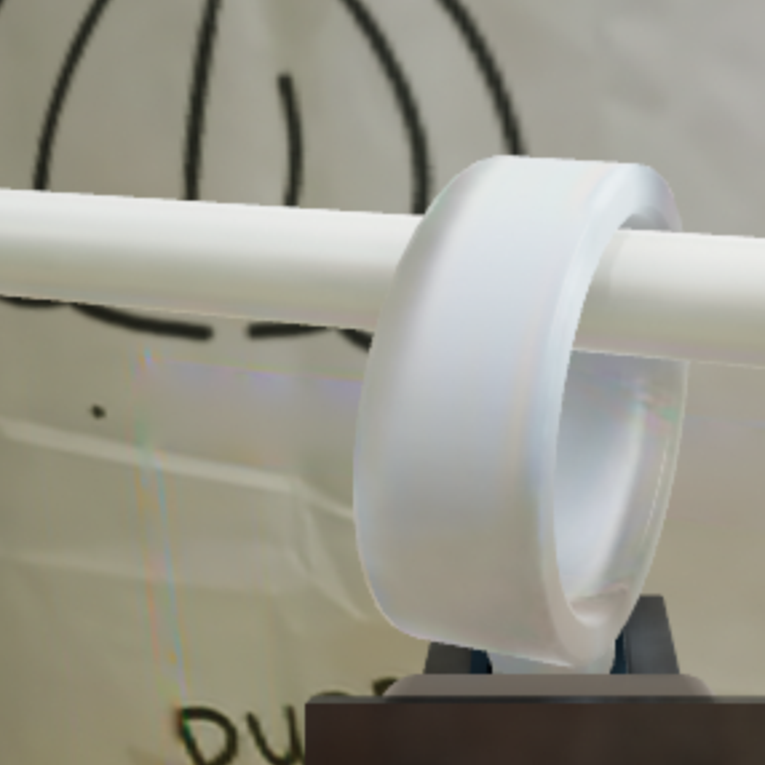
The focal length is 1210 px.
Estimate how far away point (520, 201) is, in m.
0.118
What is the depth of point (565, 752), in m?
0.067
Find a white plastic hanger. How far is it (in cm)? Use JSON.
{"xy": [538, 434], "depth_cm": 10.5}
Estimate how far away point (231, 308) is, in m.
0.142
